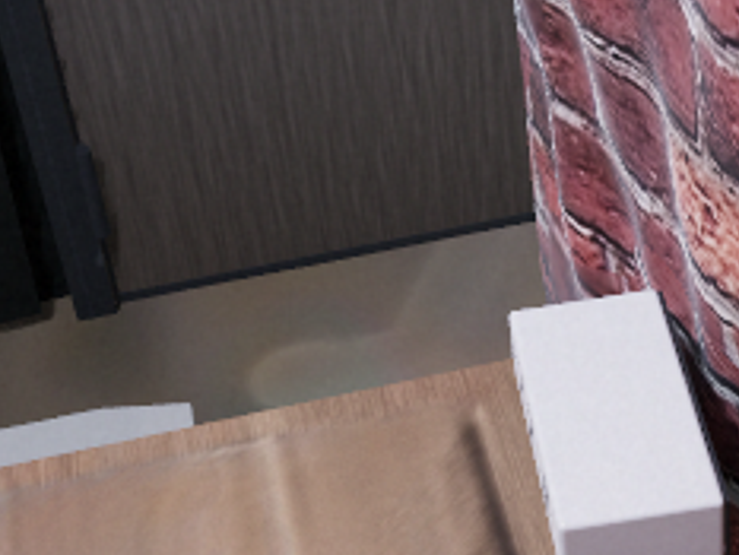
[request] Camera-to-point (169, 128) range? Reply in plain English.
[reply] Depth: 224 centimetres.
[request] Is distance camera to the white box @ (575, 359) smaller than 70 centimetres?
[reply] Nope
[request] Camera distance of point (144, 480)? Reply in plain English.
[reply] Approximately 95 centimetres.
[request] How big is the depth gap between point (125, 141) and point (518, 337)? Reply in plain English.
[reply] It's 131 centimetres deeper.
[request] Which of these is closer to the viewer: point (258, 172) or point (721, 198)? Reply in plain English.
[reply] Point (721, 198) is in front.
